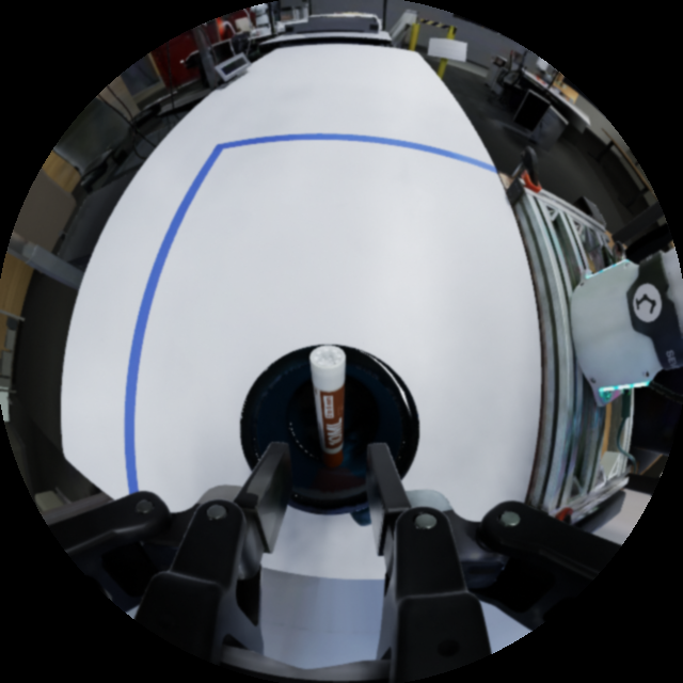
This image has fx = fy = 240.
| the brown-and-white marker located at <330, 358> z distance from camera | 128 millimetres |
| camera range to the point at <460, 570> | 23 millimetres |
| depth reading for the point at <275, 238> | 252 millimetres |
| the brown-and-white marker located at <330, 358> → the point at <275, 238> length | 191 millimetres |
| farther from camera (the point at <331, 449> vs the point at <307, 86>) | The point at <307, 86> |
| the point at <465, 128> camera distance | 317 millimetres |
